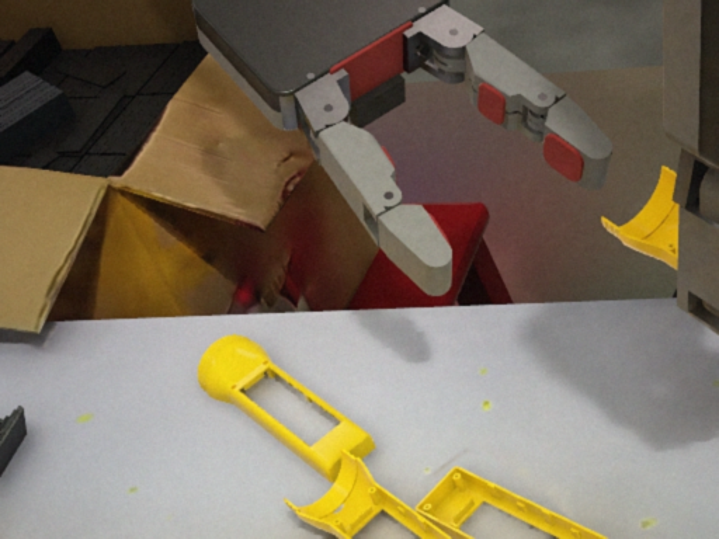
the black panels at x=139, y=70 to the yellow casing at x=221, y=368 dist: 52 cm
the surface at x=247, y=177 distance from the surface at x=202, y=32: 26 cm
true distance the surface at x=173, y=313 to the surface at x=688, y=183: 70 cm
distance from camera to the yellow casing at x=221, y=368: 97 cm
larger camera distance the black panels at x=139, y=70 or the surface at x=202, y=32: the black panels at x=139, y=70
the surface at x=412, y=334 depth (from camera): 97 cm
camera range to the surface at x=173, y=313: 123 cm
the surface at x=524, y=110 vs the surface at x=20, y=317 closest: the surface at x=524, y=110
